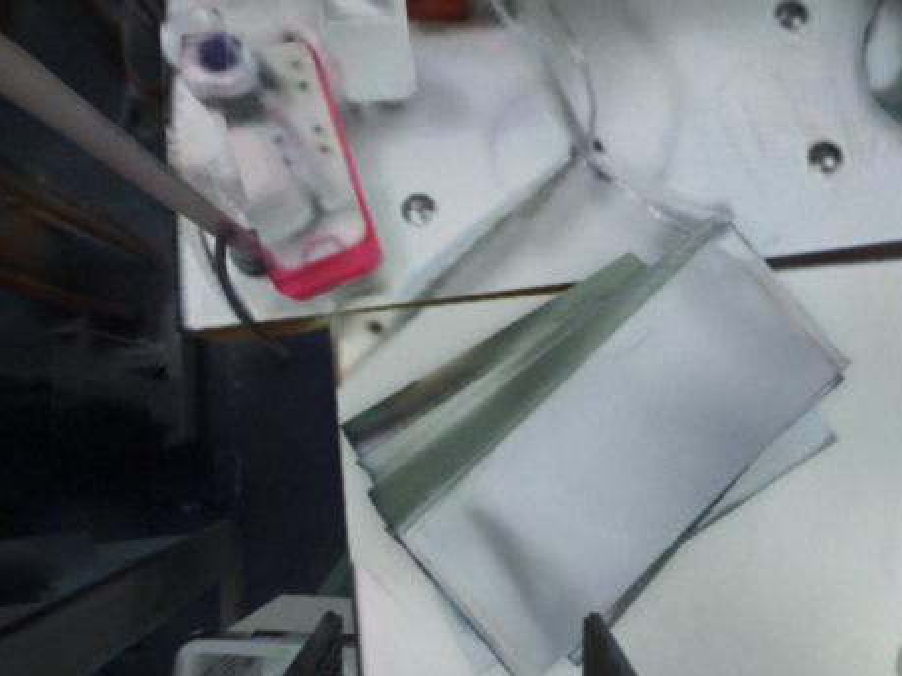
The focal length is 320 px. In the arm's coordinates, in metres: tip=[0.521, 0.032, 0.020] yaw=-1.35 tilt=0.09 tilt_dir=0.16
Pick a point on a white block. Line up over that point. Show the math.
White block: pixel (384, 60)
Spot straight below the gripper: (466, 542)
Error right in the image ≈ -0.054 m
Error up in the image ≈ 0.309 m
Image right, in the arm's axes = (cos(yaw), sin(yaw)) = (cos(-1.35), sin(-1.35)) = (0.219, -0.976)
Image up, in the arm's axes = (-sin(yaw), cos(yaw)) = (0.976, 0.219)
Move = error right × image right + error up × image up = -0.054 × (0.219, -0.976) + 0.309 × (0.976, 0.219) = (0.290, 0.120) m
Target = tip + move = (0.521, 0.032) + (0.290, 0.120) = (0.811, 0.152) m
Distance to move = √(0.290² + 0.120²) = 0.314 m
Already lined up (within 0.02 m)? 0.314 ≥ 0.02, so no
